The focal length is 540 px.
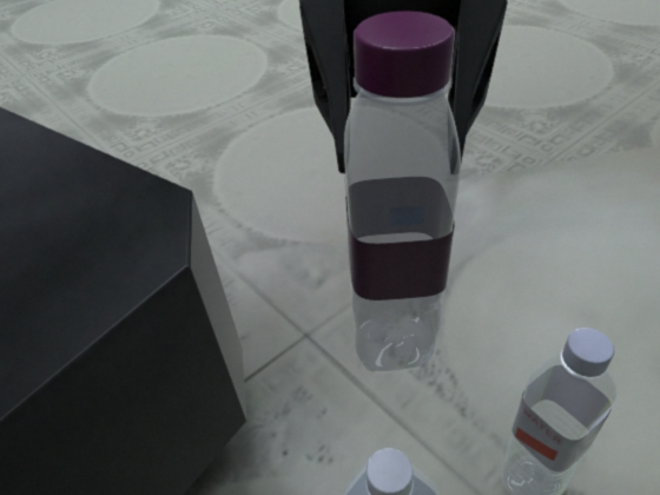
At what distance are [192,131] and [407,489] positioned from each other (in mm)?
823

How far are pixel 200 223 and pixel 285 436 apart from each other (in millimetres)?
239

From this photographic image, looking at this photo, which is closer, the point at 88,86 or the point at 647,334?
the point at 647,334

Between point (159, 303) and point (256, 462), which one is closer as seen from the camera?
point (159, 303)

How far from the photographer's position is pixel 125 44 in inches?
51.41

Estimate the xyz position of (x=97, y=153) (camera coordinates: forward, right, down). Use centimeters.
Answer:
(47.6, -20.2, -8.1)

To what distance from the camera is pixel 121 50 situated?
4.204ft

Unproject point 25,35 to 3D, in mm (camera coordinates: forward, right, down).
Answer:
(1387, -766, -532)

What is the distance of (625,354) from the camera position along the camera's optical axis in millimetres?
576

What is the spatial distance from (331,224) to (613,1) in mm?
1035

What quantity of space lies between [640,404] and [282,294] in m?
0.415

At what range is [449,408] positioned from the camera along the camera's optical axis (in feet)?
1.791

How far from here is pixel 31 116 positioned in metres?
1.073

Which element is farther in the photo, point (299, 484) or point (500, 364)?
point (500, 364)

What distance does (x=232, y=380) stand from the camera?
465 millimetres

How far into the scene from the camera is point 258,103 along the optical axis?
1.048 metres

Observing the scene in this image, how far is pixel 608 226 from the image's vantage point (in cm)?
72.4
